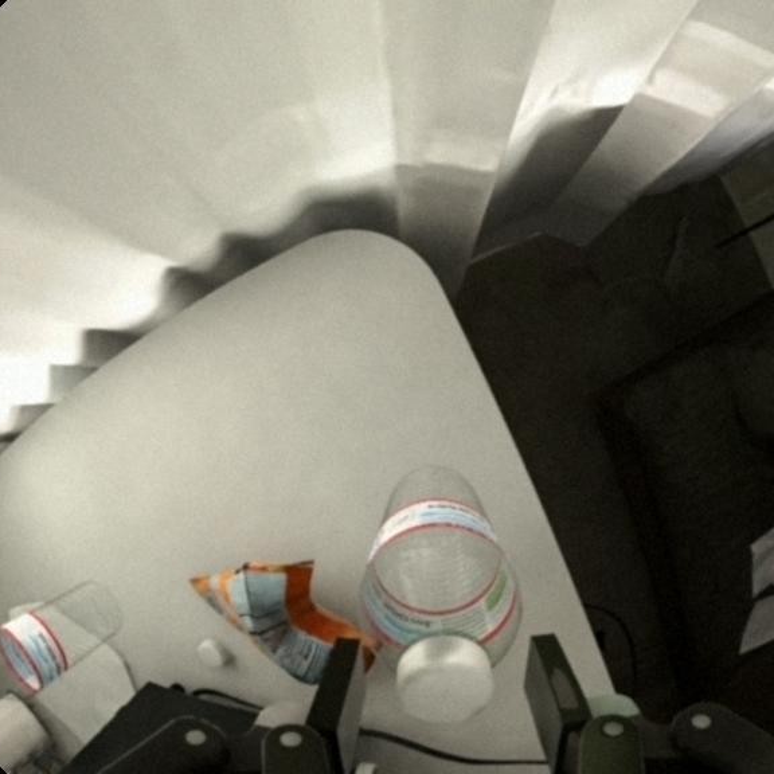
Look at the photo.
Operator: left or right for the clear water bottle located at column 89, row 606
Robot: Left
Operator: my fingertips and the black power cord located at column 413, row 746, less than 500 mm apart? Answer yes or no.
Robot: Yes
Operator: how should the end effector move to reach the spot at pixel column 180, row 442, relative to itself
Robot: 209 mm left, then 42 mm up, then 179 mm forward
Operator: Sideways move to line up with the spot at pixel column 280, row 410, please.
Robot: 116 mm left
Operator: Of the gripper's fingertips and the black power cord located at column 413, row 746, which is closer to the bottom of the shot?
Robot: The black power cord located at column 413, row 746
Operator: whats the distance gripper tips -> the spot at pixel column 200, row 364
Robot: 280 mm
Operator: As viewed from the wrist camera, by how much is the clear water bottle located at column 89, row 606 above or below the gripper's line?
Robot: 120 mm down
